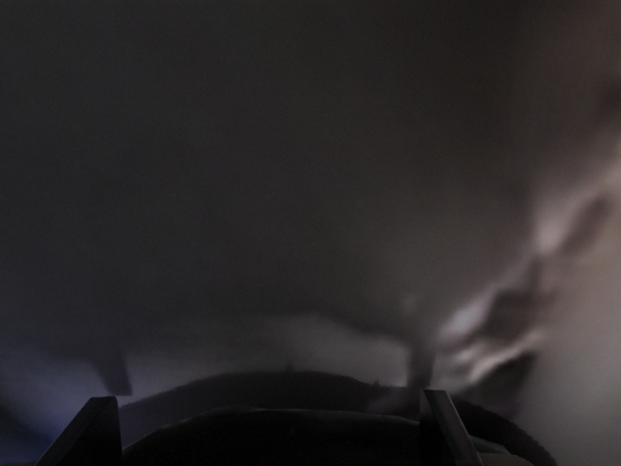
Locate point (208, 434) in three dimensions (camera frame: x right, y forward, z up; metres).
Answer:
(-0.029, 0.147, -0.058)

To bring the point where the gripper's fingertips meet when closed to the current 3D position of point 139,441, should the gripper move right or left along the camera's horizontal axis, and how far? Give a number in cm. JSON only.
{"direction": "left", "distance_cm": 4.1}

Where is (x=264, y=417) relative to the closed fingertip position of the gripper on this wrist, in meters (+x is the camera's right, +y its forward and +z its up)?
(-0.002, -0.012, -0.001)

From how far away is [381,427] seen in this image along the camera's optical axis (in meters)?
0.15

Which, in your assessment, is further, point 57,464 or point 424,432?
point 424,432

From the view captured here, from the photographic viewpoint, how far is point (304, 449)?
5.48 inches

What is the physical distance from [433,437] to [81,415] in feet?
0.30

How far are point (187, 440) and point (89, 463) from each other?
28 millimetres

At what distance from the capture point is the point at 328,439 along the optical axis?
0.467ft

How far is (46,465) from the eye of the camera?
0.367 feet

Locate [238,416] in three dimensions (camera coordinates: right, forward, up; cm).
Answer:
(-2.1, 15.1, -5.4)

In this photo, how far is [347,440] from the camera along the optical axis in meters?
0.14

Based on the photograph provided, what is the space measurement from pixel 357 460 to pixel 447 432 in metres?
0.03

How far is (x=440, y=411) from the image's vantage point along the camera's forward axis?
130mm

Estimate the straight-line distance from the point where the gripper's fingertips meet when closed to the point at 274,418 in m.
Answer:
0.01

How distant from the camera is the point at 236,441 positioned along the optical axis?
143 millimetres

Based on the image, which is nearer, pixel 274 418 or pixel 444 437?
pixel 444 437

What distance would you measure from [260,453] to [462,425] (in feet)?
0.18

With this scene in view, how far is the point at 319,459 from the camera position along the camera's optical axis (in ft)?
0.45

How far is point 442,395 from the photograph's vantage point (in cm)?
13.9

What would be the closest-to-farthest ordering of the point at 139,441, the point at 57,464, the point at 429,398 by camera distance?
1. the point at 57,464
2. the point at 429,398
3. the point at 139,441

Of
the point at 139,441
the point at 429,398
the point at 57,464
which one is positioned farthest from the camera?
the point at 139,441

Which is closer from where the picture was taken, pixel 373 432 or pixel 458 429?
pixel 458 429

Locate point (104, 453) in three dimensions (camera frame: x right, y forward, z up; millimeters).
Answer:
(-55, 136, -59)
